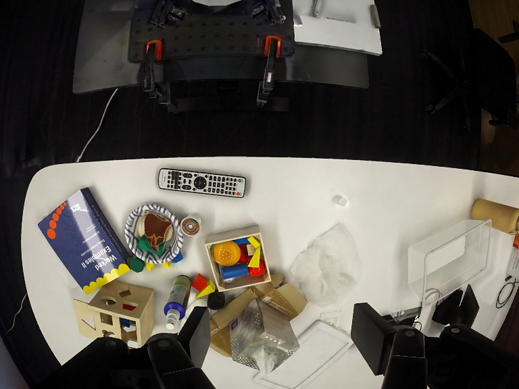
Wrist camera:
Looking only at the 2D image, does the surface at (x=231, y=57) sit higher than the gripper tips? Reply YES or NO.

YES

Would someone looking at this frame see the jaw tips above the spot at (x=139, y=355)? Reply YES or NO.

YES

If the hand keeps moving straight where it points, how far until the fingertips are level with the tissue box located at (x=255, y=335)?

about 37.4 centimeters

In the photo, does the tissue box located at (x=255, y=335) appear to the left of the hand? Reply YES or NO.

YES

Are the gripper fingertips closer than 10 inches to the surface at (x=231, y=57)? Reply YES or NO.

NO

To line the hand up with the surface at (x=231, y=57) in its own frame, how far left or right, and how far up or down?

left by 6.2 centimeters; up by 32.1 centimeters

